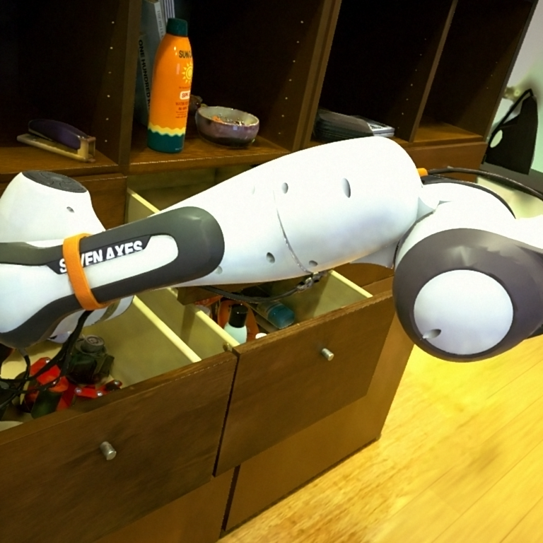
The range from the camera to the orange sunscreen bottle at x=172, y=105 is 0.859m.
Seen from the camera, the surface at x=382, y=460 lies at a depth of 1.930m.
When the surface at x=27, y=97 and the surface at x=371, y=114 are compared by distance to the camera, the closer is the surface at x=27, y=97.
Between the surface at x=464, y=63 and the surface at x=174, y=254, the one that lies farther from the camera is the surface at x=464, y=63.
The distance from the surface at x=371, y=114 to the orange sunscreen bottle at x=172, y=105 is 0.634m.
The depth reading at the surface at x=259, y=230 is 0.482m.
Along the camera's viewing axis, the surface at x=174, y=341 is 0.738m out.
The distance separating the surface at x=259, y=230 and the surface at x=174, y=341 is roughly 0.308m.
